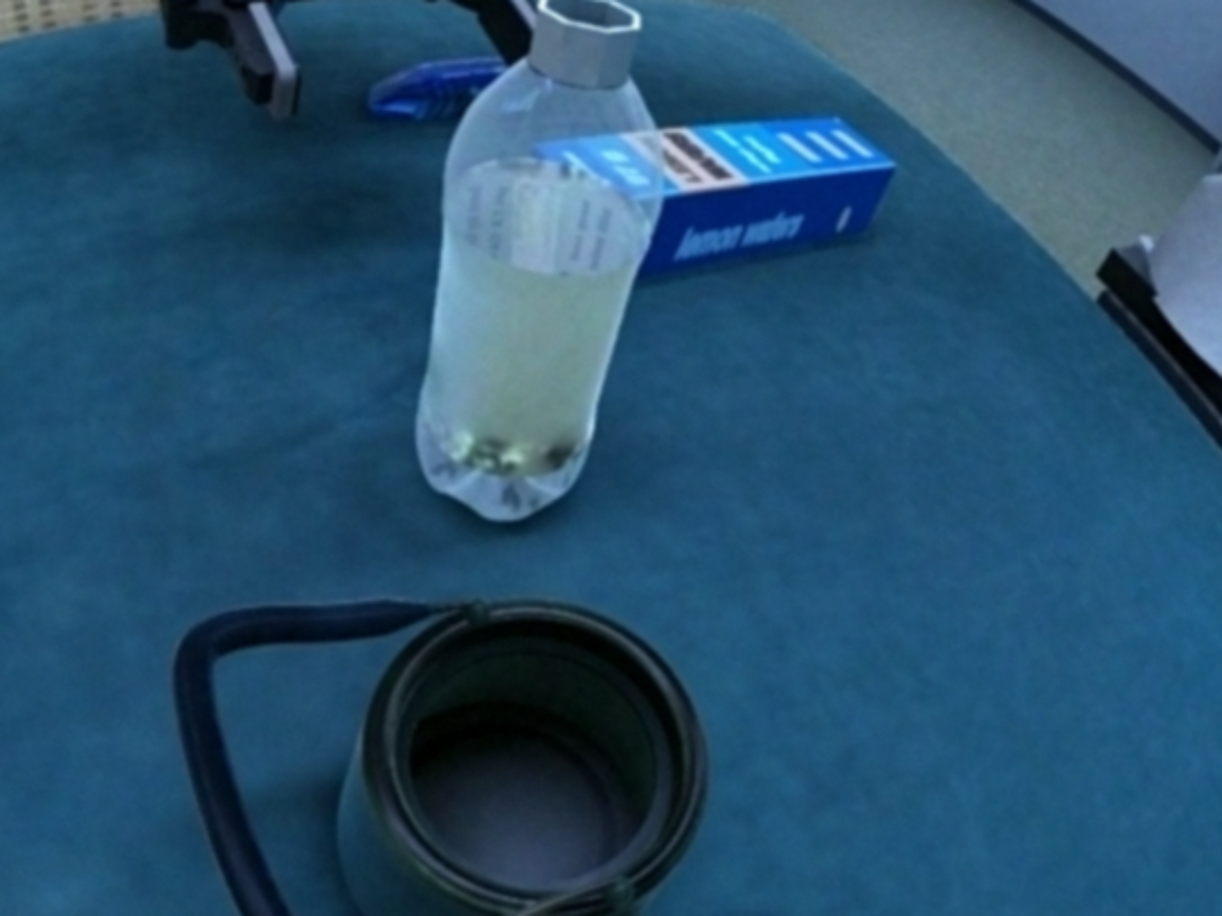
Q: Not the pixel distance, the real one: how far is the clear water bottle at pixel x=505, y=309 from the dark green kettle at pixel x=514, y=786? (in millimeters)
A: 130 millimetres
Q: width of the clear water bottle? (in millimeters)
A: 52 millimetres
